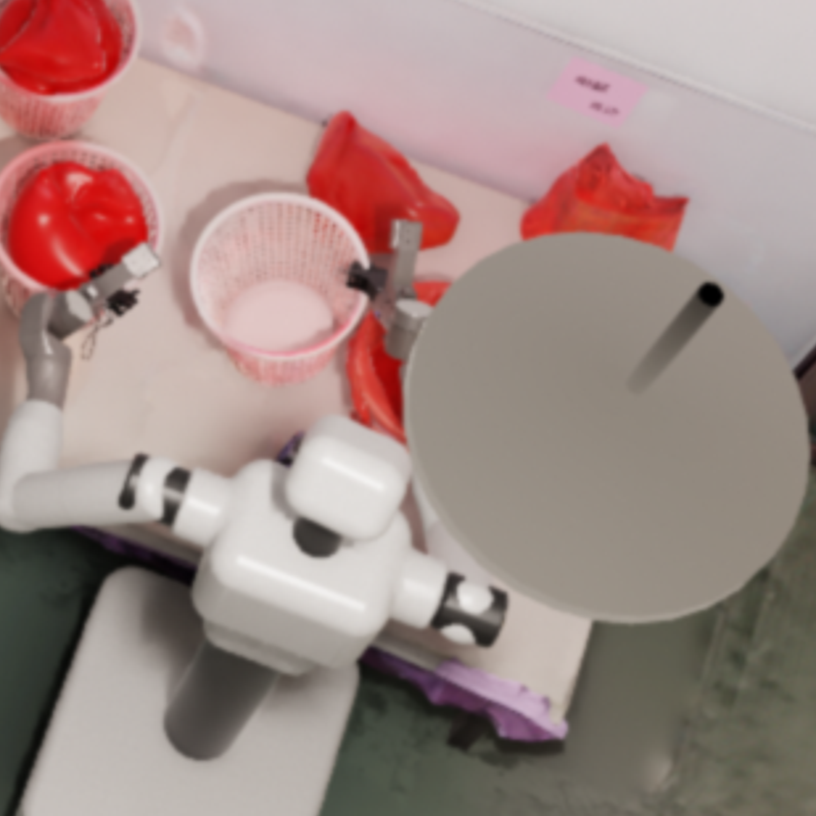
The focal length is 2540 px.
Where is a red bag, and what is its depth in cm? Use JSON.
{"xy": [56, 51], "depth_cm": 431.3}
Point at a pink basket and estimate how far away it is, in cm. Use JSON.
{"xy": [262, 318], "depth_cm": 442.5}
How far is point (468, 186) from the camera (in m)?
4.662
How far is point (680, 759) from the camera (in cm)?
470.1
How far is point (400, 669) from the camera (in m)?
4.350
